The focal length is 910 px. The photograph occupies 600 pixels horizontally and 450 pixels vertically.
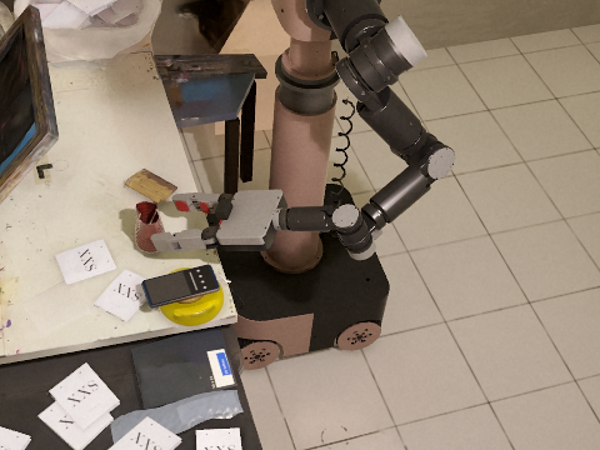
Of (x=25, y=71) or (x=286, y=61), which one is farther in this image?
(x=286, y=61)

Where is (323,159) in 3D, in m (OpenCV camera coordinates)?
(0.060, -0.171, 2.370)

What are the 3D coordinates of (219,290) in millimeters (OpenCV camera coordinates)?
(-172, 140, 1930)

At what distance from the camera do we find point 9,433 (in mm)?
1776

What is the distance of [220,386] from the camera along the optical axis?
1.88 meters

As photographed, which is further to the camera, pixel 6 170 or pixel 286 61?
pixel 286 61

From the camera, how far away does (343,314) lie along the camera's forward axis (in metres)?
2.61

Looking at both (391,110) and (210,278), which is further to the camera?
(210,278)

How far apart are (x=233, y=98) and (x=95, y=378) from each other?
115.2cm

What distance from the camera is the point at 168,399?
1855 mm

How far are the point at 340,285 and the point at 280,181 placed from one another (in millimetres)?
402

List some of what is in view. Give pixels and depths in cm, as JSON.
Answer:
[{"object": "blue-grey plastic strip", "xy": [220, 406], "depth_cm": 184.9}, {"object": "white printed card", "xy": [115, 300], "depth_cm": 192.1}, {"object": "wooden block", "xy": [146, 186], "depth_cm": 213.5}]

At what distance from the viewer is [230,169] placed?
285.6 cm

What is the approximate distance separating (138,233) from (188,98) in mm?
843

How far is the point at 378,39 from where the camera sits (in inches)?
66.57

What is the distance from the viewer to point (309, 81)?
2.16 meters

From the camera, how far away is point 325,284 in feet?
8.66

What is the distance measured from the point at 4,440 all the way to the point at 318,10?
41.95 inches
